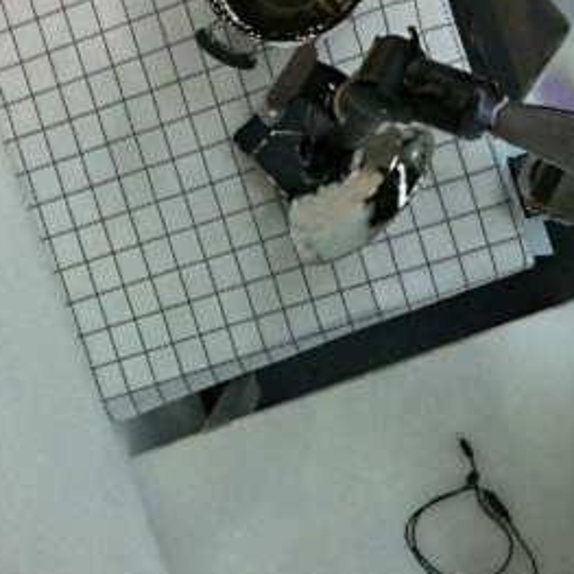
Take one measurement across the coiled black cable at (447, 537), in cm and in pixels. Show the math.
Actual span ≈ 13.4 cm
Opposite edges: (416, 556), (503, 504)
Span in the image = sqrt((503 - 416)^2 + (556 - 504)^2) = 101 px
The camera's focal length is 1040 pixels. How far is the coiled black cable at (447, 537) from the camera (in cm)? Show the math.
Distance from the camera = focal length * actual span / span in the image = 1040 * 13.4 / 101 = 138.0 cm
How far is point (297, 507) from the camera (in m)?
1.410
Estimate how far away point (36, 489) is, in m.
1.082
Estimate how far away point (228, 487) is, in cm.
142.2
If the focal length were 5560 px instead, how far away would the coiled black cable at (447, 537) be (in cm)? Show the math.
Distance from the camera = focal length * actual span / span in the image = 5560 * 13.4 / 101 = 737.7 cm
